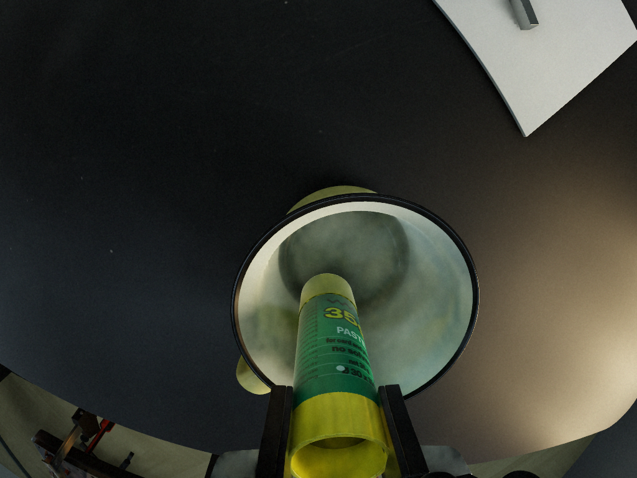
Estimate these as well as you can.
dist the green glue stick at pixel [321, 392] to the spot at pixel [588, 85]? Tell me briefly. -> About 27.9 centimeters apart.
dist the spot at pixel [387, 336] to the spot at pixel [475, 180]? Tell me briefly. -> About 11.3 centimeters apart.
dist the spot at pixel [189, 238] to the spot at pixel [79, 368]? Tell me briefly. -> About 20.6 centimeters apart.
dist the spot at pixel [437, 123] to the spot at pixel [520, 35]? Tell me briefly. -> About 9.7 centimeters apart.
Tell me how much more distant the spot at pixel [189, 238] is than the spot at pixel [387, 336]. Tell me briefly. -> It's 3.3 centimeters deeper.
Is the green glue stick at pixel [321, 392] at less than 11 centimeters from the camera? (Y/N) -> Y
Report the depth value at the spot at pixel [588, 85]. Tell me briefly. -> It's about 15.8 centimeters away.
